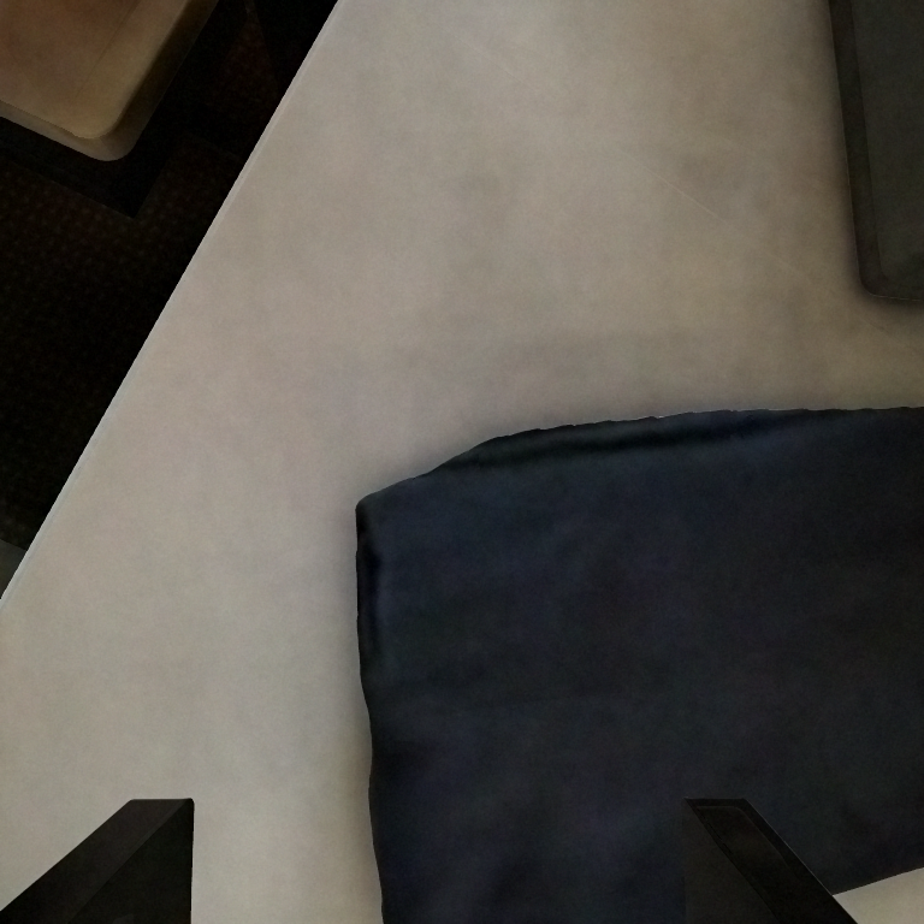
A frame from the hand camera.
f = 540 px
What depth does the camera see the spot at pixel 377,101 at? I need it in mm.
174 mm.

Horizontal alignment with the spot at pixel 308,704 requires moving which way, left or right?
Left.

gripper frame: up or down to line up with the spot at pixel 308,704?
Down.

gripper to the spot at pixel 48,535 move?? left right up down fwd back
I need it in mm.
Left: 113 mm, up: 35 mm, forward: 82 mm.

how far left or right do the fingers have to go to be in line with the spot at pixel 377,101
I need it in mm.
Left: 24 mm.

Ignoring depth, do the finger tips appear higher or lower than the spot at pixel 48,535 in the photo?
Lower.

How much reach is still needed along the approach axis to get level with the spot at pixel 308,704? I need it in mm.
91 mm.

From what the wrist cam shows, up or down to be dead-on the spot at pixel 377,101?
Up.

